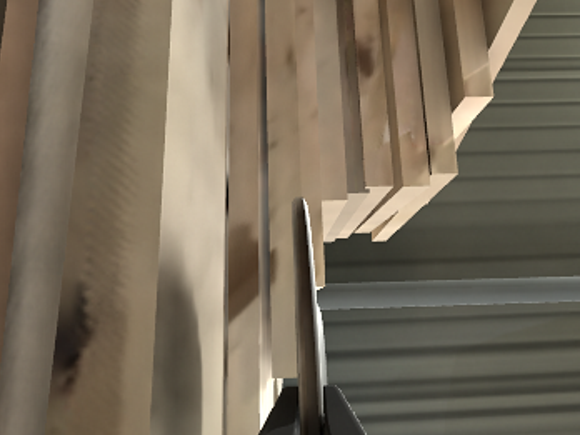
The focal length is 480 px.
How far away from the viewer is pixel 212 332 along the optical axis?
0.191 metres

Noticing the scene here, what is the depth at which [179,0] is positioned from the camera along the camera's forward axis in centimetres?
14.6

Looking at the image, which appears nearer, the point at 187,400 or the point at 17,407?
the point at 17,407

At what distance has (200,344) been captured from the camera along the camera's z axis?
0.555 ft

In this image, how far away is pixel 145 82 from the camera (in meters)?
0.132

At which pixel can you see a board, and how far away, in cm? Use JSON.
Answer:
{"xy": [432, 77], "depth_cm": 33.3}

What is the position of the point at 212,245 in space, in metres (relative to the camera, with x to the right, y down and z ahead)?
(-0.030, 0.010, 0.194)

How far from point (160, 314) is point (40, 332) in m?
0.033

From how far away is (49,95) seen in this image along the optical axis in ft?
0.451

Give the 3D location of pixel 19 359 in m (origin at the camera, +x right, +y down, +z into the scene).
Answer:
(-0.068, 0.035, 0.128)

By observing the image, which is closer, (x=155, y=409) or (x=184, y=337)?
(x=155, y=409)

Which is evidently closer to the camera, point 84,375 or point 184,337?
point 84,375

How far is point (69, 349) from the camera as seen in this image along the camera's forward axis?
0.118m

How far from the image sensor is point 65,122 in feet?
0.447

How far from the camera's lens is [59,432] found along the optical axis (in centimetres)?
11.4

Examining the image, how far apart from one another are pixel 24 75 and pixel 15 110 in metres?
0.012

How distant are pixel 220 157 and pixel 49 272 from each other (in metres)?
0.103

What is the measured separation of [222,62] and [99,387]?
163 mm
